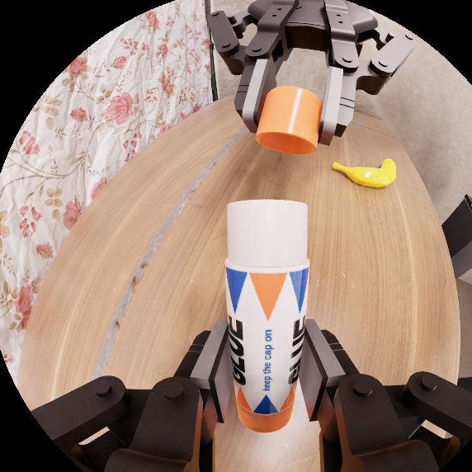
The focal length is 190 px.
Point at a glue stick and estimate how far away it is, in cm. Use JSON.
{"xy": [266, 267], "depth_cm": 4.7}
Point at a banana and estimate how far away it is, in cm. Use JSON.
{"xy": [369, 174], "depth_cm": 26.2}
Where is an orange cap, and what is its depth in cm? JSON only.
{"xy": [279, 129], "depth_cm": 5.9}
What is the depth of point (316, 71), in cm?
47.2
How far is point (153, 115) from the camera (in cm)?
36.7
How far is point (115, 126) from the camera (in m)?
0.275
